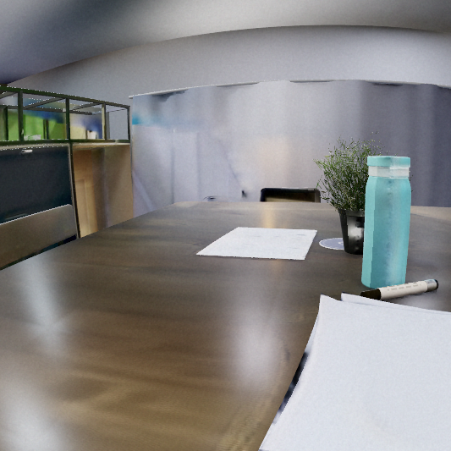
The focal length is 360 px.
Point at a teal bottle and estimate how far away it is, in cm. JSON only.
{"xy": [385, 231], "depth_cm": 48.1}
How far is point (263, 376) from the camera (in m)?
0.320
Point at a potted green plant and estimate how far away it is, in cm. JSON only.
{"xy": [350, 227], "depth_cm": 68.2}
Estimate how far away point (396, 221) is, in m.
0.474
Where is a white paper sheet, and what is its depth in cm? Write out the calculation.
Pixel: (227, 244)
Edge pixels: (215, 241), (310, 244)
Apparent size = sqrt((310 - 215)^2 + (244 - 241)^2) = 95 px
True size ≈ 22.2 cm
Depth = focal length * true size / apparent size = 360 * 22.2 / 95 = 84.1 cm
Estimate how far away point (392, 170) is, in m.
0.460
